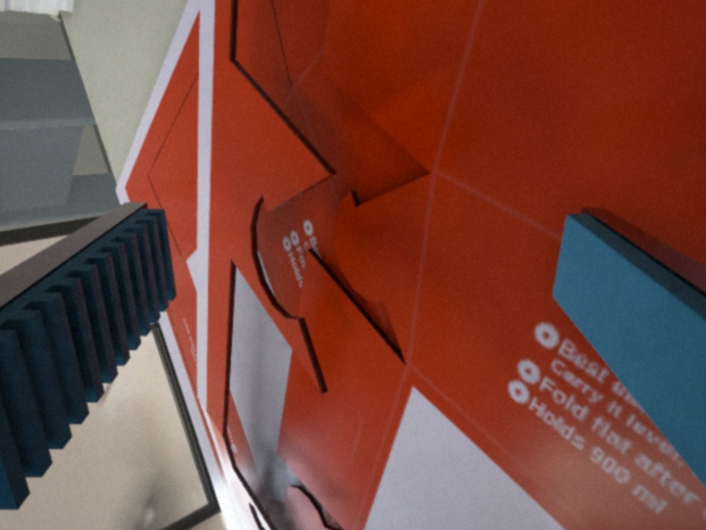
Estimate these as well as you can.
camera range to point <575, 125> ... 11.6 cm
point <364, 66>/point <609, 324> closer to camera ... point <609, 324>
point <115, 313> or point <345, 416> farther away ... point <345, 416>
camera proximity point <550, 271> vs point <126, 242> ... point <126, 242>
point <126, 242> distance from point <550, 271> ... 10.0 cm
straight-line distance point <575, 125> to point <364, 66> ... 7.5 cm
